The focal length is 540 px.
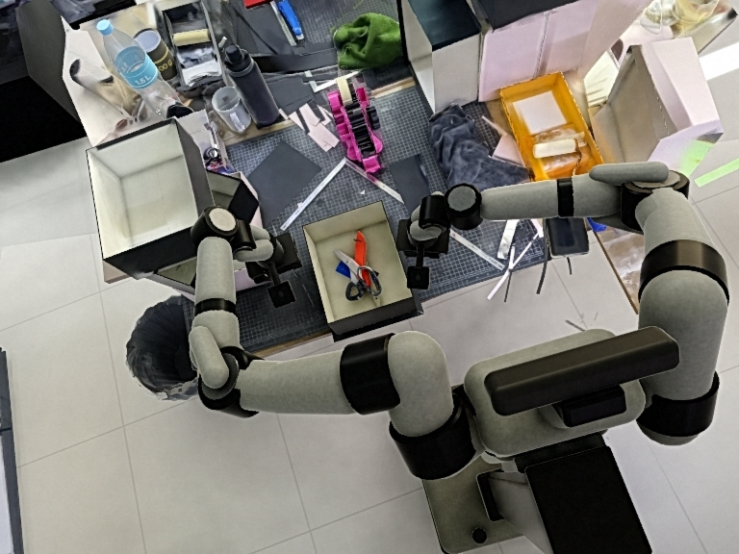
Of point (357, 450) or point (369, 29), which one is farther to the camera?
point (357, 450)

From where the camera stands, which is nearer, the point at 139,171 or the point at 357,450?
the point at 139,171

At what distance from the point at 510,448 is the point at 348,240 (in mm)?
785

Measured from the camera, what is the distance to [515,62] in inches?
50.71

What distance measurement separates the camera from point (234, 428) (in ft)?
6.503

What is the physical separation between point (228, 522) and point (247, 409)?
1384 mm

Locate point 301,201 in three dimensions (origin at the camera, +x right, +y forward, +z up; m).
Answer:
(-0.174, 1.385, 0.194)

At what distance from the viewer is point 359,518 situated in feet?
5.964

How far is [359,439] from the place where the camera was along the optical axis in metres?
1.905

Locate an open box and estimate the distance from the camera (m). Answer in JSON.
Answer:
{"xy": [144, 236], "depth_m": 1.147}

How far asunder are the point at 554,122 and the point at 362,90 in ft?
1.626

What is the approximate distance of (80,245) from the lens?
7.704 ft

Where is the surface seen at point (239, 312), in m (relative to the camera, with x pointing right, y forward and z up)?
(-0.316, 1.307, -0.085)

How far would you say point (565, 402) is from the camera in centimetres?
50.0

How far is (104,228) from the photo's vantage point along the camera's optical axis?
41.47 inches

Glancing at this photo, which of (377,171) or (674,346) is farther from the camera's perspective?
(377,171)

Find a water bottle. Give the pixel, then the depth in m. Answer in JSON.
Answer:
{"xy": [118, 51], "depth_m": 1.297}

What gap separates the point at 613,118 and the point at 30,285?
232.3 centimetres

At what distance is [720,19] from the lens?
54.60 inches
